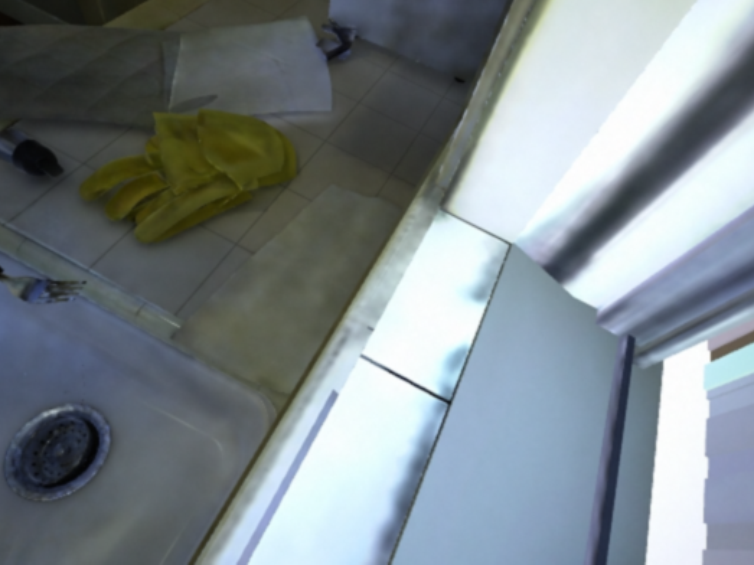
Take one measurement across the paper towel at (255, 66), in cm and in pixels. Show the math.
Physical size: about 24.0 cm
Opposite edges: (174, 71), (327, 62)
Apparent size = sqrt((327 - 174)^2 + (71 - 62)^2) = 153 px
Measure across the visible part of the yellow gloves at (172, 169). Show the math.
Physical size: about 21.9 cm
Opposite edges: (109, 199), (269, 124)
Apparent size = sqrt((269 - 109)^2 + (199 - 124)^2) = 177 px
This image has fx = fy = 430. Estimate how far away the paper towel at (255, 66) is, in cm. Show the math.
Distance from the camera = focal length * physical size / apparent size = 430 * 24.0 / 153 = 67.5 cm
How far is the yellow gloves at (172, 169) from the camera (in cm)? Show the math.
Distance from the camera = focal length * physical size / apparent size = 430 * 21.9 / 177 = 53.2 cm
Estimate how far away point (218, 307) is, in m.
0.47
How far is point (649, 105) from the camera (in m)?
0.16
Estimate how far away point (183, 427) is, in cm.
56.8
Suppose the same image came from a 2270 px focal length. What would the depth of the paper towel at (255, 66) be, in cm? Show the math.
Distance from the camera = focal length * physical size / apparent size = 2270 * 24.0 / 153 = 356.1 cm
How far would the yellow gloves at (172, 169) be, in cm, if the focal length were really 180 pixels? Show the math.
Distance from the camera = focal length * physical size / apparent size = 180 * 21.9 / 177 = 22.3 cm
